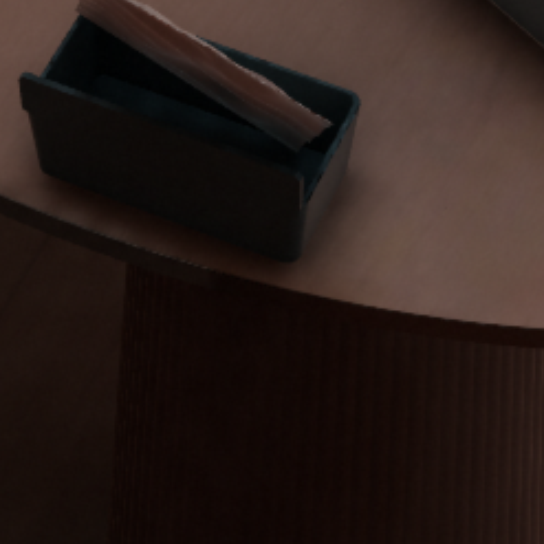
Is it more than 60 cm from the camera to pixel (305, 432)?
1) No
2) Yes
2
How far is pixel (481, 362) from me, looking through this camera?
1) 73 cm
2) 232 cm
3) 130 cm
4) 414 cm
3
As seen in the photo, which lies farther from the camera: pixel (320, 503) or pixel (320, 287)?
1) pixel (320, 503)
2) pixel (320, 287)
1
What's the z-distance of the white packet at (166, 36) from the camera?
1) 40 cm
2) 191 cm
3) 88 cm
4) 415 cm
3
